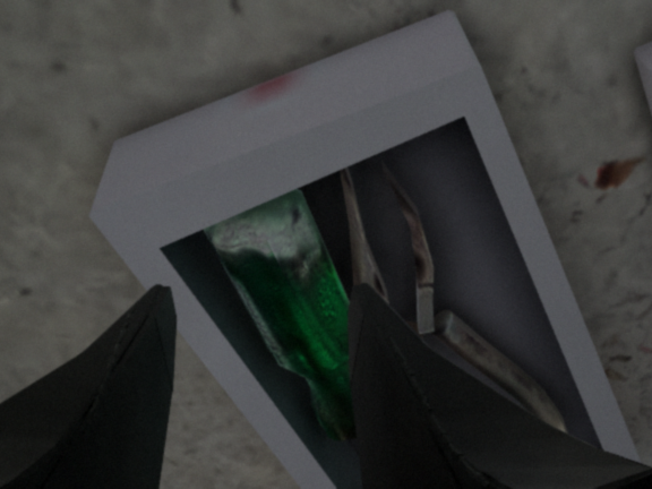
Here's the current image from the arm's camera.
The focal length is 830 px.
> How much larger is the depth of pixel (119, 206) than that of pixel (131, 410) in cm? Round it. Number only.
8
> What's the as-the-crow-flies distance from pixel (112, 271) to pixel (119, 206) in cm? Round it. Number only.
6
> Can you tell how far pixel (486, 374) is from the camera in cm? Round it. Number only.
25
